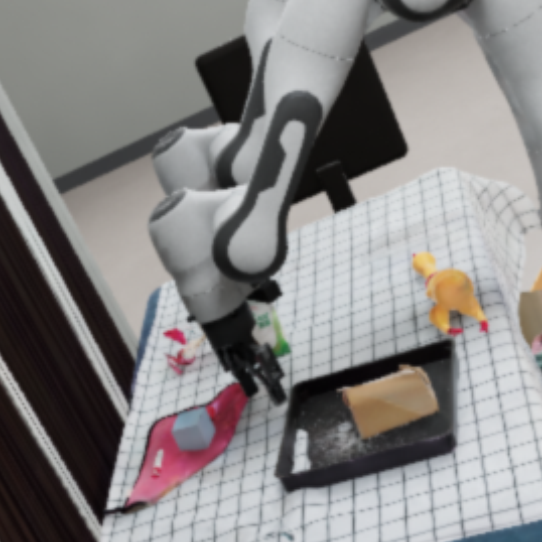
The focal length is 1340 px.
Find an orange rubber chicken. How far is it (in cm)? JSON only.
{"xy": [446, 287], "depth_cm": 223.5}
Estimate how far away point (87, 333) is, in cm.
324.9
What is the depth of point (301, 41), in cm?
172.2
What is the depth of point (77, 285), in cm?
344.9
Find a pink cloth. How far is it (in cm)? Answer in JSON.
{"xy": [170, 472], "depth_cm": 226.6}
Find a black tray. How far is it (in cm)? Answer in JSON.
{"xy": [321, 420], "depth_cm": 218.7}
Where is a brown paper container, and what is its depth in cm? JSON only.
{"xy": [373, 405], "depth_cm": 205.0}
